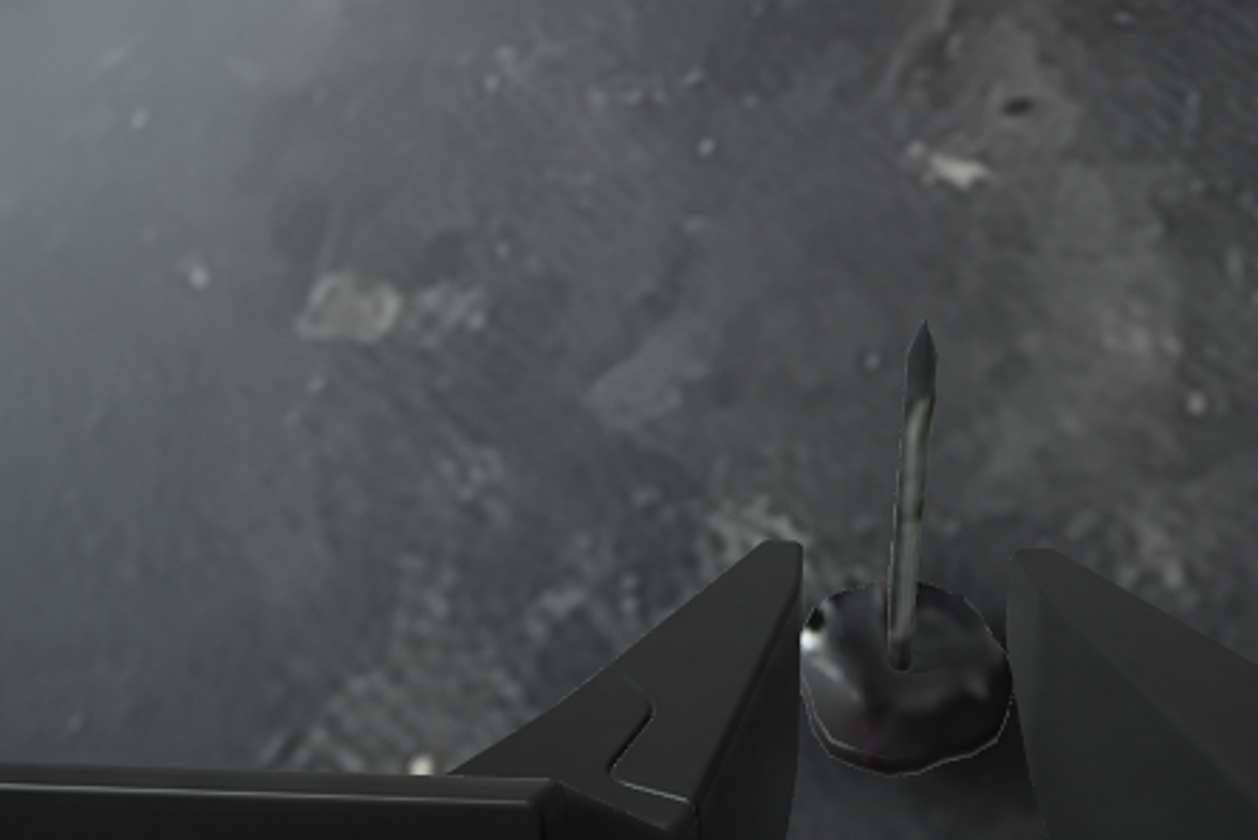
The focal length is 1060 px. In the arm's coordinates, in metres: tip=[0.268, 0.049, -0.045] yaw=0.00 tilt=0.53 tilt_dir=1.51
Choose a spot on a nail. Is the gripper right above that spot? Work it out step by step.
Nail: pixel (889, 705)
Spot straight below the gripper: (869, 602)
Error right in the image ≈ 0.001 m
Error up in the image ≈ -0.013 m
Image right, in the arm's axes = (cos(yaw), sin(yaw)) = (cos(0.00), sin(0.00)) = (1.000, 0.000)
Image up, in the arm's axes = (-sin(yaw), cos(yaw)) = (0.000, 1.000)
Move = error right × image right + error up × image up = 0.001 × (1.000, 0.000) + (-0.013) × (0.000, 1.000) = (0.001, -0.013) m
Goal = tip + move = (0.268, 0.049) + (0.001, -0.013) = (0.269, 0.036) m
Length of the move = √(0.001² + (-0.013)²) = 0.013 m
Lined up (within 0.02 m)? 0.013 < 0.02, so yes
